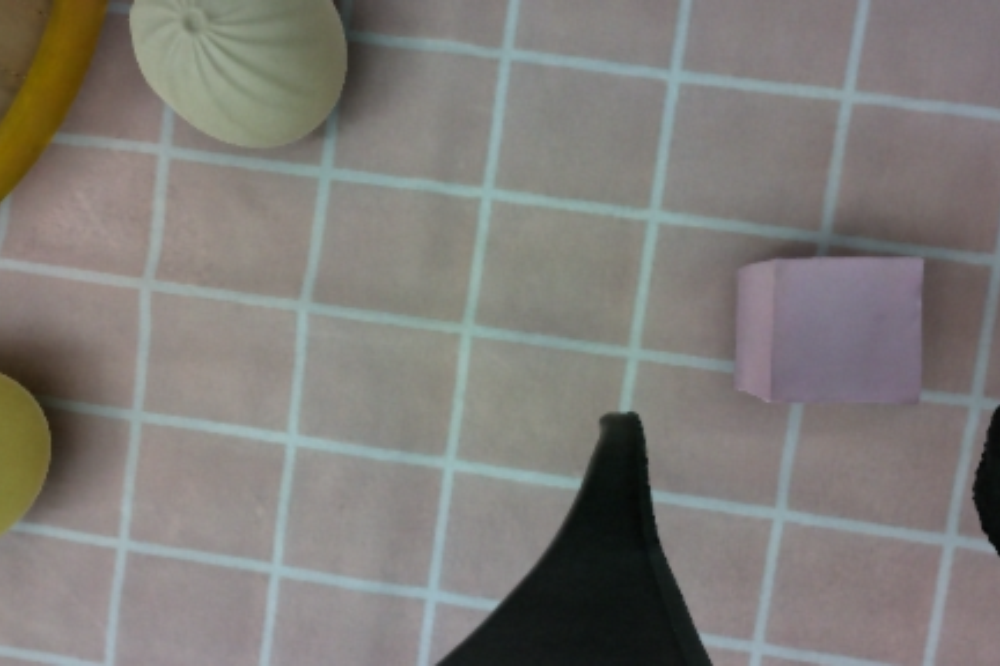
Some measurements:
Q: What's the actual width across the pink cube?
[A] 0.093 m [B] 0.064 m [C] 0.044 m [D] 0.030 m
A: C
